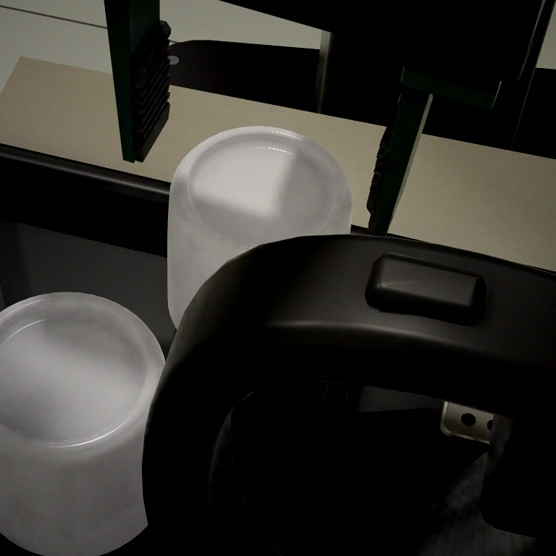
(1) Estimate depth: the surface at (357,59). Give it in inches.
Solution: Approx. 33.1 inches
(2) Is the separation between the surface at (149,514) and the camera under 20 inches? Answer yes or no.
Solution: Yes
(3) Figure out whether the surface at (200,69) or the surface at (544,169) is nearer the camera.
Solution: The surface at (544,169)
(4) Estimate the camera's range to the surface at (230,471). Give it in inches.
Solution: Approx. 12.5 inches
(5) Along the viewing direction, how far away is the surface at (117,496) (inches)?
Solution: Approx. 15.7 inches
